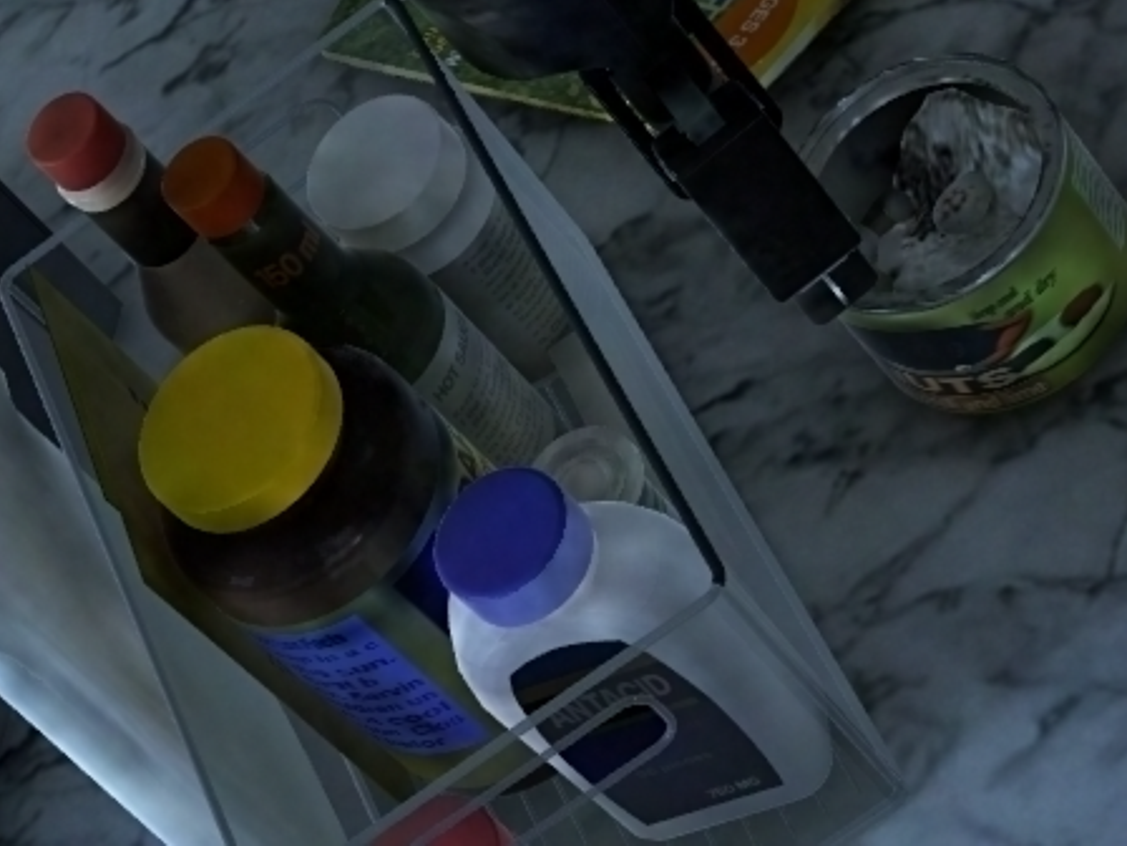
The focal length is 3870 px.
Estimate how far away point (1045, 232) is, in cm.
104.7
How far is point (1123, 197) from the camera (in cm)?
111.0
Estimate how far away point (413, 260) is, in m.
1.122
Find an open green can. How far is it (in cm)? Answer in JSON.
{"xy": [999, 230], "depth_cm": 108.8}
